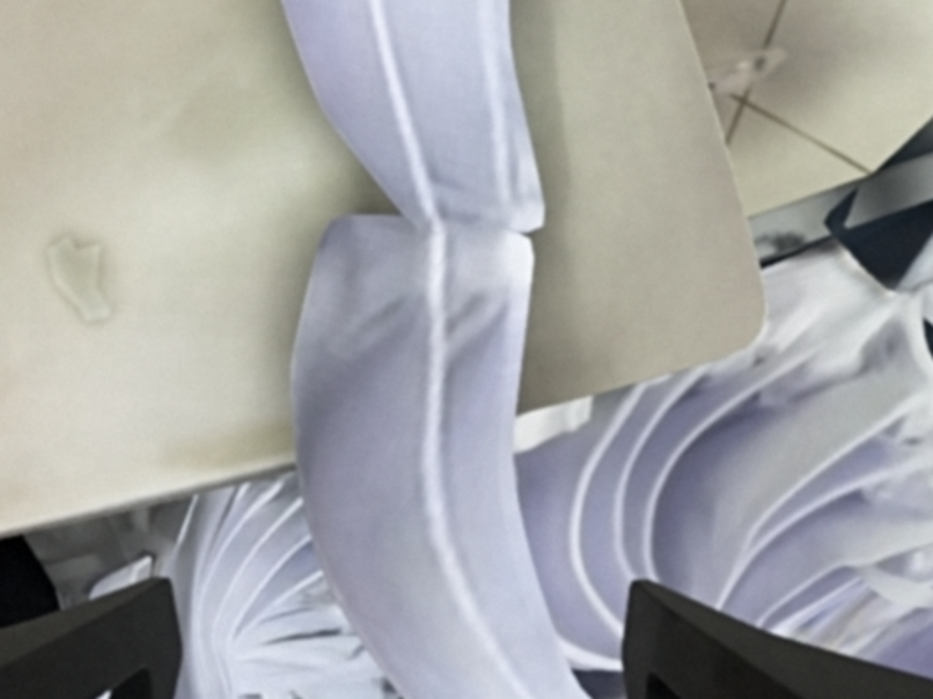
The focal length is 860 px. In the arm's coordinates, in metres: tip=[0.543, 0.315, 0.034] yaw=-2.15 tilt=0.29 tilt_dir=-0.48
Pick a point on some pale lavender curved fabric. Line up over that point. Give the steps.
Pale lavender curved fabric: at (404, 85)
Going straight down, the gripper lands at: (402, 604)
Gap right in the image ≈ -0.001 m
Gap up in the image ≈ 0.083 m
Image right, in the arm's axes = (cos(yaw), sin(yaw)) = (cos(-2.15), sin(-2.15)) = (-0.547, -0.837)
Image up, in the arm's axes = (-sin(yaw), cos(yaw)) = (0.837, -0.547)
Move = gap right × image right + gap up × image up = -0.001 × (-0.547, -0.837) + 0.083 × (0.837, -0.547) = (0.070, -0.045) m
Goal = tip + move = (0.543, 0.315) + (0.070, -0.045) = (0.613, 0.270) m
Distance to move = √(0.070² + (-0.045)²) = 0.083 m
Lined up to begin with (within 0.02 m)? 0.083 ≥ 0.02, so no
